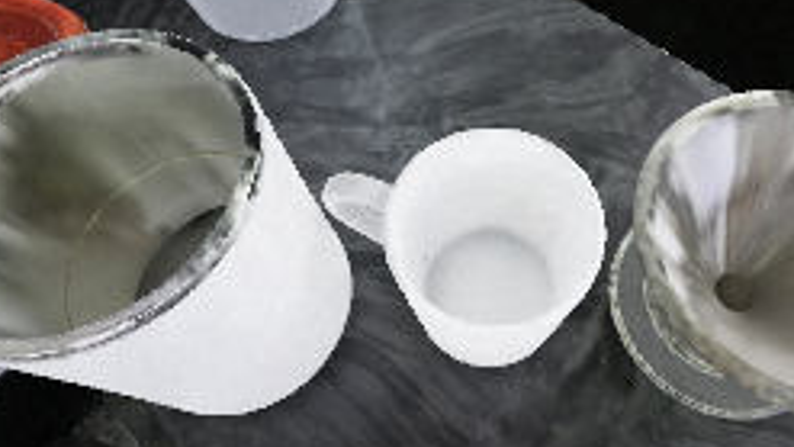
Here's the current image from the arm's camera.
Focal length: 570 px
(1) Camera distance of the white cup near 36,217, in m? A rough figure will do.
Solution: 0.19m
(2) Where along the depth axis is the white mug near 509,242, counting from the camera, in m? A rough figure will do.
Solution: 0.27m
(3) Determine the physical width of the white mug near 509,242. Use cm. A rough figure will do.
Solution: 7cm
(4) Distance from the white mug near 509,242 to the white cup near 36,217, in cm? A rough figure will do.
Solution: 18cm
